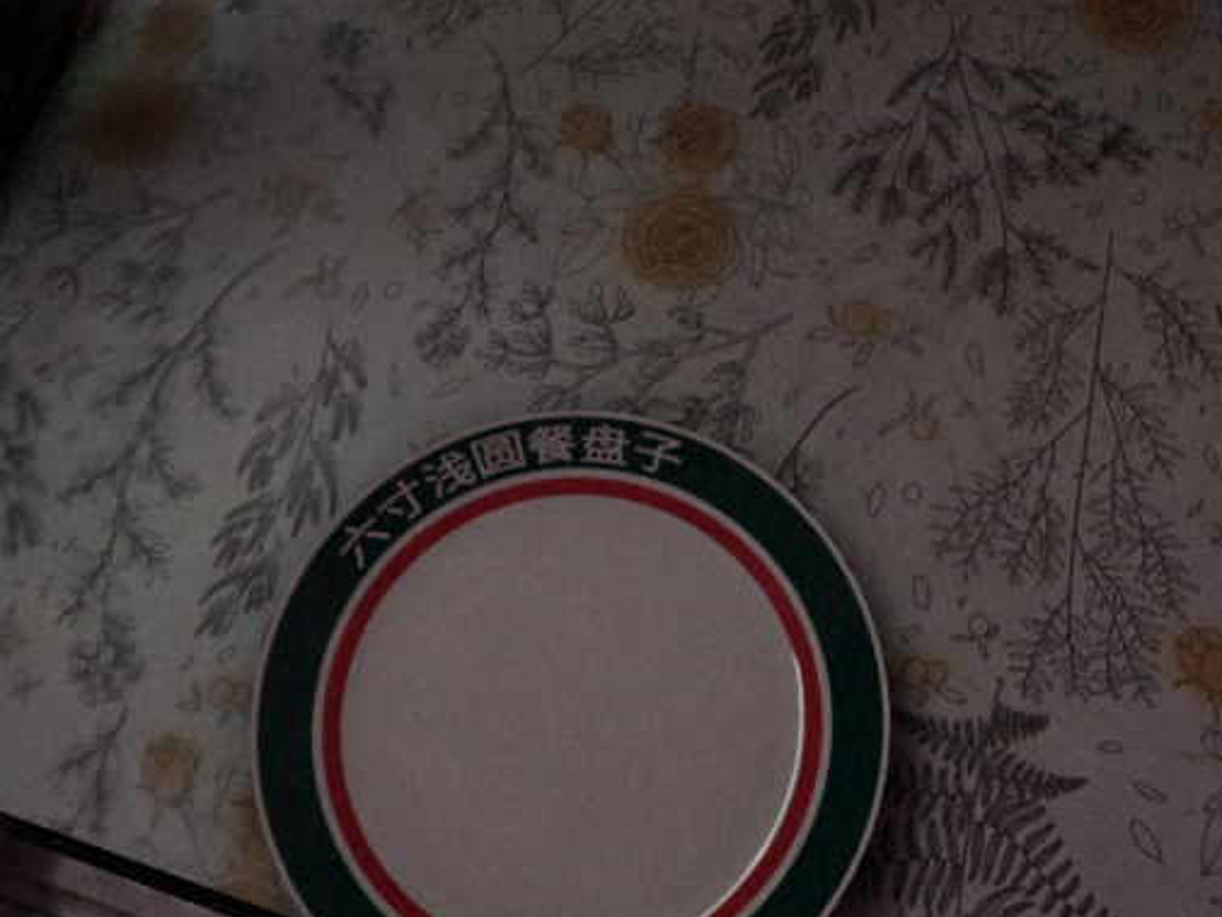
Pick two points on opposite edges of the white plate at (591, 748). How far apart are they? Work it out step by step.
True size ≈ 18.1 cm
Opposite edges: (251, 733), (889, 733)
Size in pixels = 889 − 251 = 638 px
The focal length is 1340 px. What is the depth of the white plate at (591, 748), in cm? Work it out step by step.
Distance = focal length × true size ÷ size in pixels = 1340 × 18.1 ÷ 638 = 38.0 cm
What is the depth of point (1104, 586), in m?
0.399
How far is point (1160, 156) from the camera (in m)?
0.451
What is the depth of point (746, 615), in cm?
40.0
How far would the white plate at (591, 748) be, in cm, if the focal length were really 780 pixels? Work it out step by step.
Distance = focal length × true size ÷ size in pixels = 780 × 18.1 ÷ 638 = 22.1 cm
